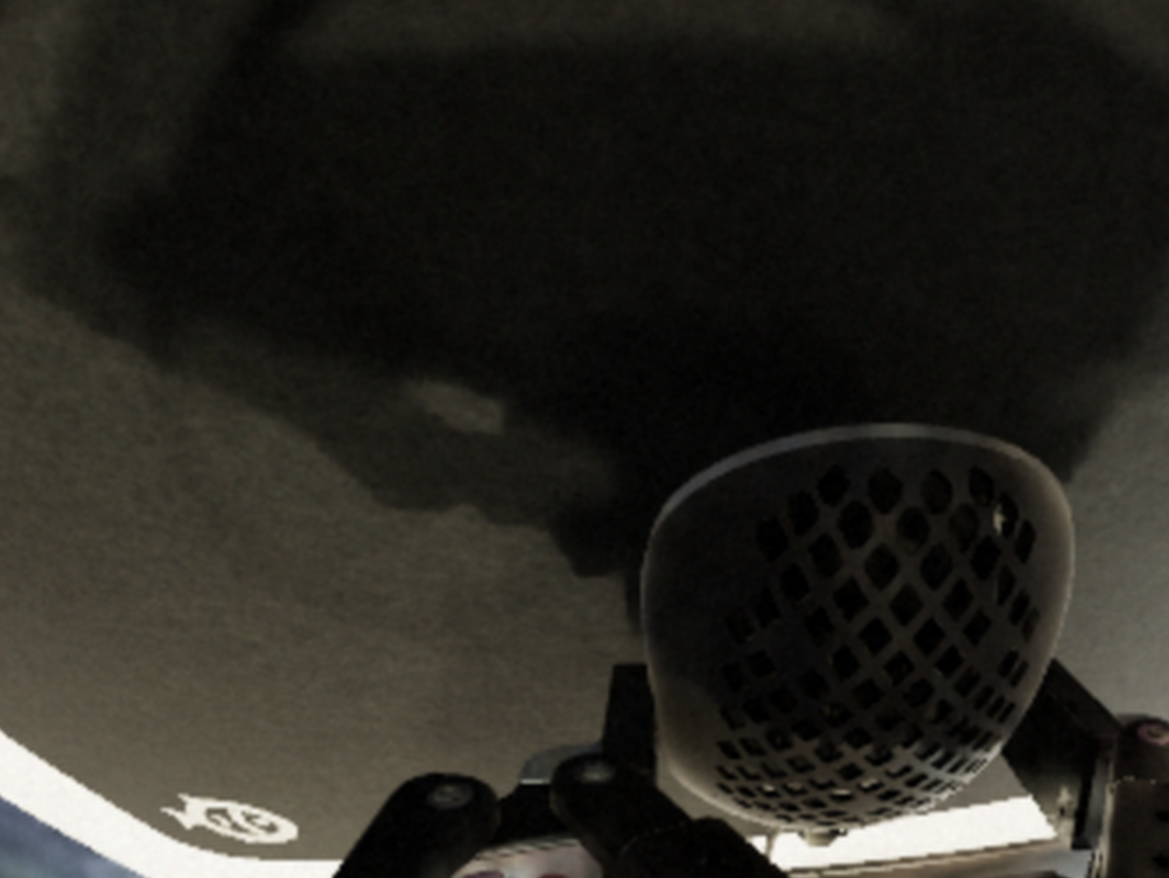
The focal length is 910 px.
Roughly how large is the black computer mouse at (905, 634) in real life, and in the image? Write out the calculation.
Physical size ≈ 6.2 cm
Edge pixels: (644, 634), (1060, 634)
Size in the image = 1060 − 644 = 416 px
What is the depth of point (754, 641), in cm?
11.8
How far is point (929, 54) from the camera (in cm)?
10.5
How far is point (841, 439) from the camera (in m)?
0.112
